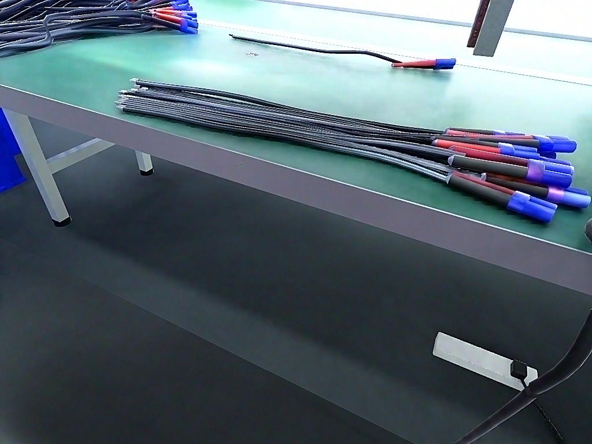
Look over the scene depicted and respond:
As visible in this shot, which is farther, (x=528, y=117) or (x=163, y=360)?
(x=163, y=360)

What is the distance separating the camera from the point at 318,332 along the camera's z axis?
1025 mm

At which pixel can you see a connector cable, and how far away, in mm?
(509, 166), 229 mm

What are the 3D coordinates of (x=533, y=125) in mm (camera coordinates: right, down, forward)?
(219, -89, 331)

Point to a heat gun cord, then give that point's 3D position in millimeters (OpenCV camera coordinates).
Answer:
[514, 404], at (138, 116, 227)

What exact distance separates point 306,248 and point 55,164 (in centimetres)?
91.9

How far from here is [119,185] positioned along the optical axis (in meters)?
1.565

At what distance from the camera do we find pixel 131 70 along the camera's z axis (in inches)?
15.73

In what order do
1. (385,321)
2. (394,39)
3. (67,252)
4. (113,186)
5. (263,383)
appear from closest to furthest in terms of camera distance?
(394,39) < (263,383) < (385,321) < (67,252) < (113,186)

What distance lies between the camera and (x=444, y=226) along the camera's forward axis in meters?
0.216

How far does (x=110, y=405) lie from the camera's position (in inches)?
32.95

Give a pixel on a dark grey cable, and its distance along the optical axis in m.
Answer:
(351, 133), 0.284 m

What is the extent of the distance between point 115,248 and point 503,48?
4.059ft

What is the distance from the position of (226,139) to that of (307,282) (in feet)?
3.081

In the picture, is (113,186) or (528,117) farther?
(113,186)

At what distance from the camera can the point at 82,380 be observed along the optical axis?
880mm

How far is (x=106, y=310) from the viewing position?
1047 mm

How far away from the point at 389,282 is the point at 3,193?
1.570 metres

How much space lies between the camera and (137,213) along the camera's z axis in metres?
1.417

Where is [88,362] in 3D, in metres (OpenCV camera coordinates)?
(-0.530, 0.359, 0.917)
